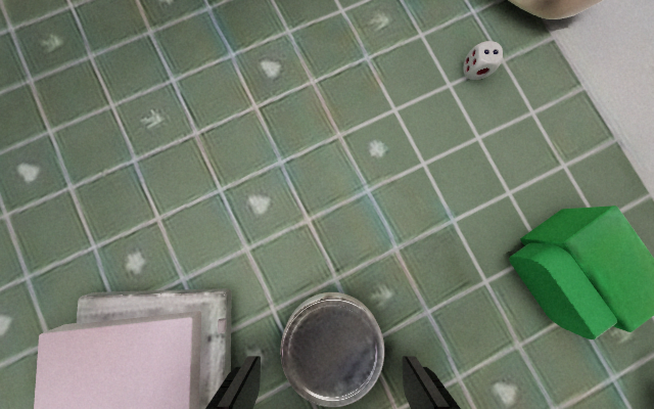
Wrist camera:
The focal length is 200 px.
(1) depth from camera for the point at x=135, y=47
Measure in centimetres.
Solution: 16.3 centimetres
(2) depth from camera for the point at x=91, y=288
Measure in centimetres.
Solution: 14.6 centimetres
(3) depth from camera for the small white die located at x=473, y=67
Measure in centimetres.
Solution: 15.2 centimetres
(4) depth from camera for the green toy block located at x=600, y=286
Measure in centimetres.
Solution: 12.0 centimetres
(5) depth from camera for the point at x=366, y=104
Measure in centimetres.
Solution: 16.0 centimetres
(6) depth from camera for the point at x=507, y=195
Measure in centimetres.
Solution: 15.5 centimetres
